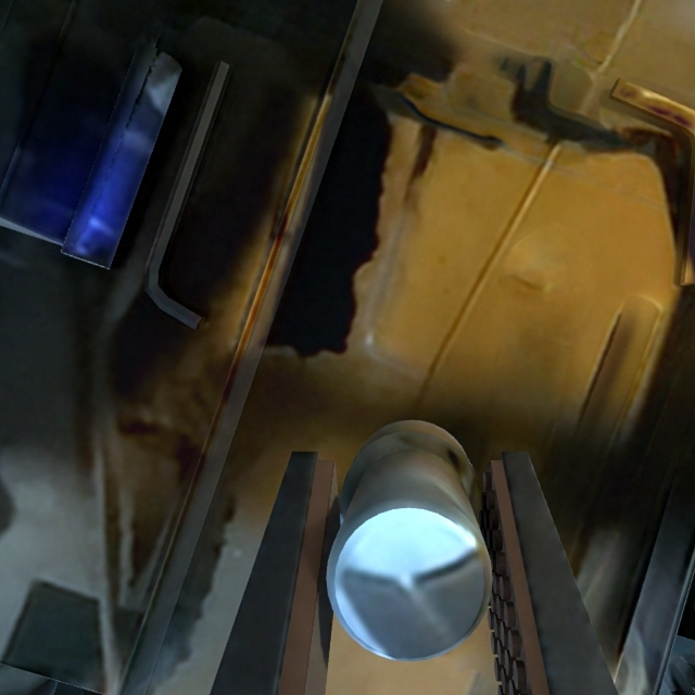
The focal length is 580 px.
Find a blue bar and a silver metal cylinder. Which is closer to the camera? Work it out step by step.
Blue bar: pixel (155, 66), depth ≈ 19.8 cm
Silver metal cylinder: pixel (431, 599), depth ≈ 7.5 cm
Compare the depths: 7.5 < 19.8
Answer: silver metal cylinder
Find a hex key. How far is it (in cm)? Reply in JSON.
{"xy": [191, 160], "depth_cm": 20.7}
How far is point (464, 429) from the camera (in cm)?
22.5
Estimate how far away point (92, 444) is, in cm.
20.6
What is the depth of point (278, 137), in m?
0.216
